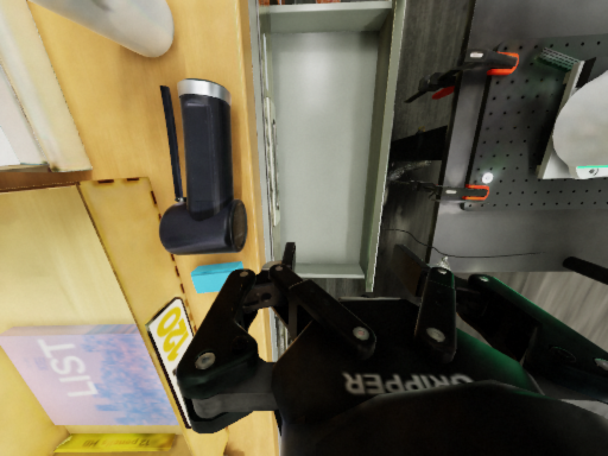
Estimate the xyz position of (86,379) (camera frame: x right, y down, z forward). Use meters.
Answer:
(-0.359, 0.250, 0.324)

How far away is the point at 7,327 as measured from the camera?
1.061 feet

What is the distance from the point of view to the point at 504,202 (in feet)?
1.389

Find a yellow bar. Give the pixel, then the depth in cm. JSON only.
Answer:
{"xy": [137, 444], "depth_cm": 37.5}

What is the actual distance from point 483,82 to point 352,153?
0.870 ft

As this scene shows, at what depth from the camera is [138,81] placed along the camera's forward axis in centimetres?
21.1

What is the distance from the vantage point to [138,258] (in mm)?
219

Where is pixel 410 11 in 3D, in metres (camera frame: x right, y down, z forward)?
(0.496, -1.012, 0.916)

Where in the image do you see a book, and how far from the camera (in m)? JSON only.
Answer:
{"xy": [42, 84], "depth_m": 0.203}

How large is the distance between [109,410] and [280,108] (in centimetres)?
65.6

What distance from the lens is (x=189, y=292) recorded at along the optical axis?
0.292 m

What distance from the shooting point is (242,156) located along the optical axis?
0.753 feet

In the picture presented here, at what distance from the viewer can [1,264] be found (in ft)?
0.938

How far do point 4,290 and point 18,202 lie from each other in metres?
0.162

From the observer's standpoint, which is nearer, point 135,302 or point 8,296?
point 135,302

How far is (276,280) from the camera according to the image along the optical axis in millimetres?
102

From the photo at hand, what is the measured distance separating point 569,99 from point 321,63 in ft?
1.417

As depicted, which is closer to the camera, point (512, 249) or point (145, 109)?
point (145, 109)

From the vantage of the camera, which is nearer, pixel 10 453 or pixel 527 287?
pixel 10 453
